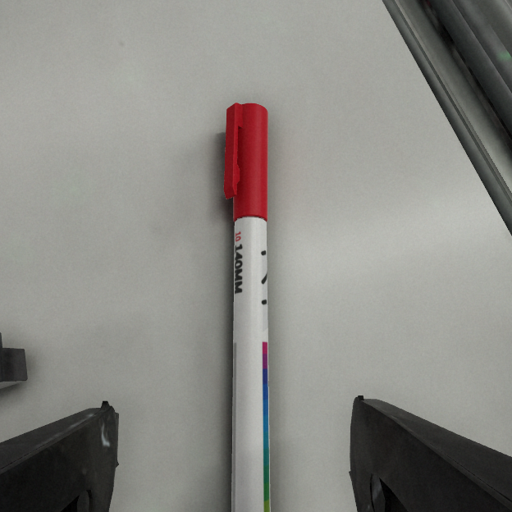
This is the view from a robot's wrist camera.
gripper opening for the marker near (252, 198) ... 0.014 metres
